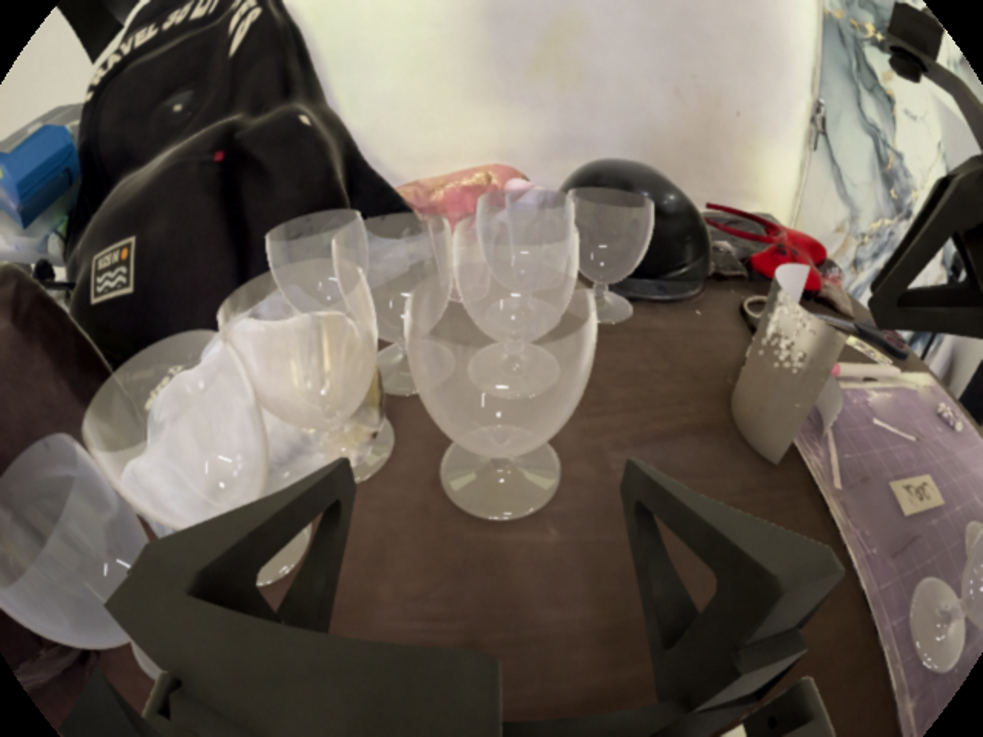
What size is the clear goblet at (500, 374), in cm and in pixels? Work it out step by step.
Real size ≈ 12.7 cm
Opposite edges: (500, 259), (500, 520)
Size in the image = 520 − 259 = 261 px
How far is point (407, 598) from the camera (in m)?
0.152
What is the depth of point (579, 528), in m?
0.180
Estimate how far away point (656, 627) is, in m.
0.087
